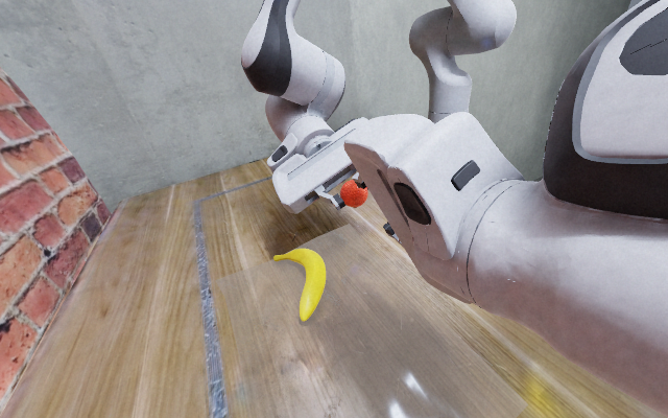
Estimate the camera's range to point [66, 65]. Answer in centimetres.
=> The depth is 70.8 cm.
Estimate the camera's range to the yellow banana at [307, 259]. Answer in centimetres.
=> The depth is 45.3 cm.
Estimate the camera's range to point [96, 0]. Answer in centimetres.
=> The depth is 68.3 cm.
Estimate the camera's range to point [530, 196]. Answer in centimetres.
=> The depth is 13.0 cm.
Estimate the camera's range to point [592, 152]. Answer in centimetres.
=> The depth is 9.8 cm.
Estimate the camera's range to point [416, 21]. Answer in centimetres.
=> The depth is 67.0 cm.
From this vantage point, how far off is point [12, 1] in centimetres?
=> Approximately 62.4 cm.
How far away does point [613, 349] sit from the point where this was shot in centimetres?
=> 9.1 cm from the camera.
